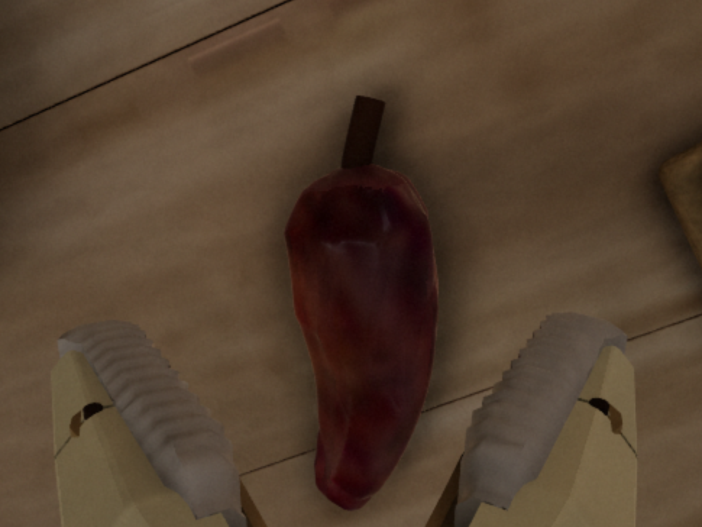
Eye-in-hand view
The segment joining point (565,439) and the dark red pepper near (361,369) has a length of six inches.
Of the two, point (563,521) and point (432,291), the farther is point (432,291).
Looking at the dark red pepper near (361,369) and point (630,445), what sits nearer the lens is point (630,445).
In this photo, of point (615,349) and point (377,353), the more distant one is point (377,353).
